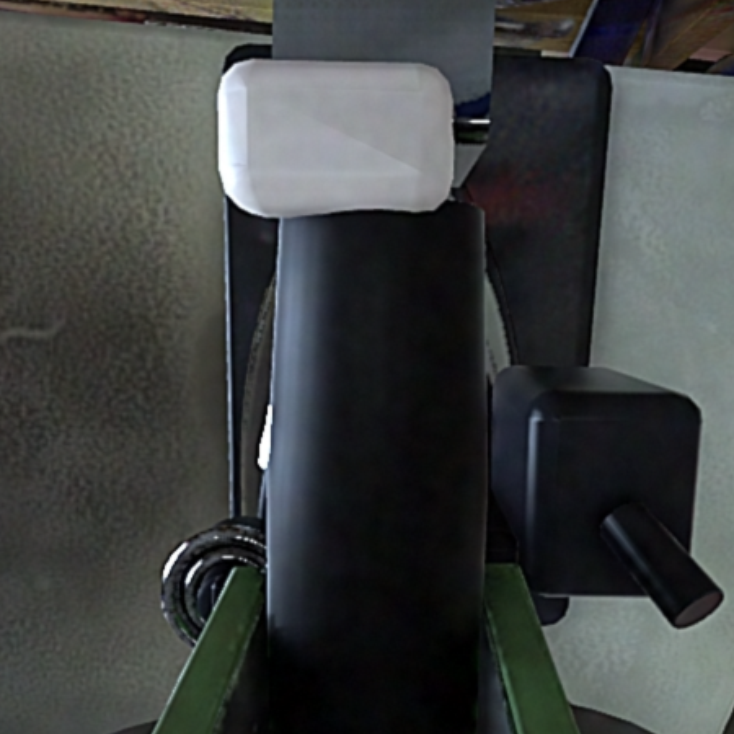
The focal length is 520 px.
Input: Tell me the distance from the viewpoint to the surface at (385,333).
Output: 2.3 inches.
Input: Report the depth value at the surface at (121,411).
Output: 8.3 inches.
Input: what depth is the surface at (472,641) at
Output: 2.7 inches.
